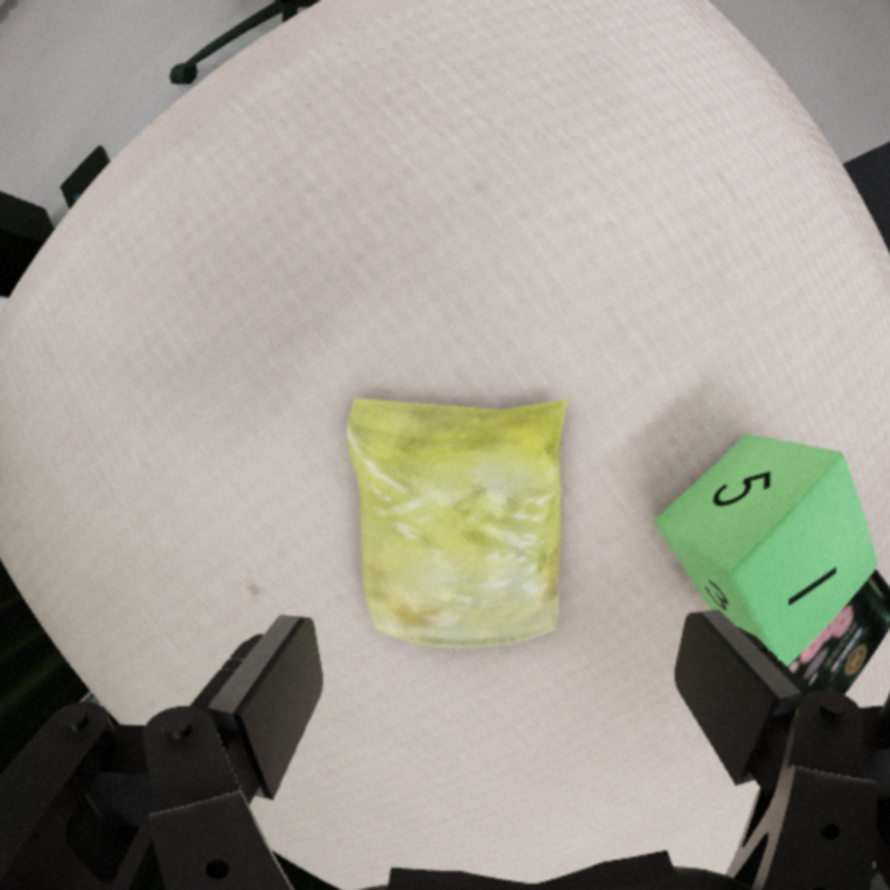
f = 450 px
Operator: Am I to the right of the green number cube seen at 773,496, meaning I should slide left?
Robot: No
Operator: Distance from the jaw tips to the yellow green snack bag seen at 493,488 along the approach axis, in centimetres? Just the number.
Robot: 8.1
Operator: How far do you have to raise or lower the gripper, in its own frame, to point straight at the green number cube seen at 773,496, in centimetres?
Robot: 2.0 up
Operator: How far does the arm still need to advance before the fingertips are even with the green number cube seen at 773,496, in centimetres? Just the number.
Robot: 5.3
